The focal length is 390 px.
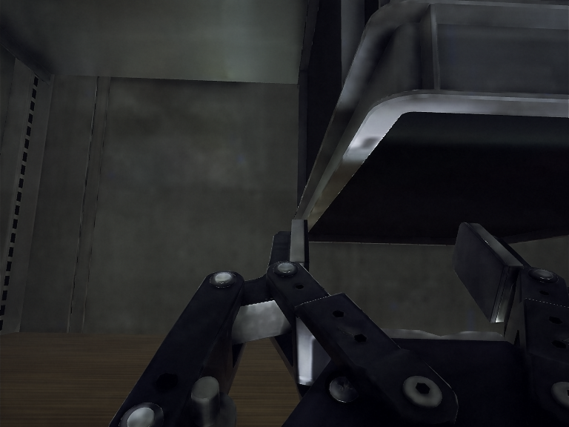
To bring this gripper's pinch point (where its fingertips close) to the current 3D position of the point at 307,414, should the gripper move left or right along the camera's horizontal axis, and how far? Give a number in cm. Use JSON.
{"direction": "left", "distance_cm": 3.6}

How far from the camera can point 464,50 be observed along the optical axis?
0.170 meters

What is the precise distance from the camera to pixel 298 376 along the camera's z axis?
10.5cm

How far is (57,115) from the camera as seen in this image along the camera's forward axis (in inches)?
30.94

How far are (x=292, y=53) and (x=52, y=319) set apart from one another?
0.656 meters

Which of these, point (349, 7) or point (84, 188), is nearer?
point (349, 7)

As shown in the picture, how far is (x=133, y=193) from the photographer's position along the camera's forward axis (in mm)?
769

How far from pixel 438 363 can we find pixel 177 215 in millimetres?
724

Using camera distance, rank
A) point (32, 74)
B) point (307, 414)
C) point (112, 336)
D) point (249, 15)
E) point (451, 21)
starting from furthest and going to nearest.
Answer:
point (32, 74), point (112, 336), point (249, 15), point (451, 21), point (307, 414)

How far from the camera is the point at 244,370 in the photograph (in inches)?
17.10

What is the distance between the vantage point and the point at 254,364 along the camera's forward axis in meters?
0.466

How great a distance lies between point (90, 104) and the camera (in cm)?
79.2

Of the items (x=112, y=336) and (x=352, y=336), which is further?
(x=112, y=336)

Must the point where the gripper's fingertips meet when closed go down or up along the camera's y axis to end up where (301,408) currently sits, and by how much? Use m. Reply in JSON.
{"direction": "down", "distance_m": 0.029}

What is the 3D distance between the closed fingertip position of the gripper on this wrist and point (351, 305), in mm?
79

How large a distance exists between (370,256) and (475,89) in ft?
2.032

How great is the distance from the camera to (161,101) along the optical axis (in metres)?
0.805

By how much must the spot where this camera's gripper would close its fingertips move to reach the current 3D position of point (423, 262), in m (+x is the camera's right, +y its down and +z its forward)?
(0.236, 0.087, 0.600)

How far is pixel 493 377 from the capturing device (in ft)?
0.265

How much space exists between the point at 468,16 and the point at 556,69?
45mm

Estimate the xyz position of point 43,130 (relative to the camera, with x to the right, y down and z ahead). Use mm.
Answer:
(-479, -164, 766)

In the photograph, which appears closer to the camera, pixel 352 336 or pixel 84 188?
pixel 352 336

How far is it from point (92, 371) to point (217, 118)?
0.535 metres

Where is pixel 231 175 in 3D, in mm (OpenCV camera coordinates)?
(-107, -77, 783)

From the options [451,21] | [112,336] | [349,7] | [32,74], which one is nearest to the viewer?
[451,21]

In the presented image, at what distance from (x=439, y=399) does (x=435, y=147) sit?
0.216 meters

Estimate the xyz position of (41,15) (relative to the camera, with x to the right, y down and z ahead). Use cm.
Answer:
(-37.9, -30.8, 60.3)
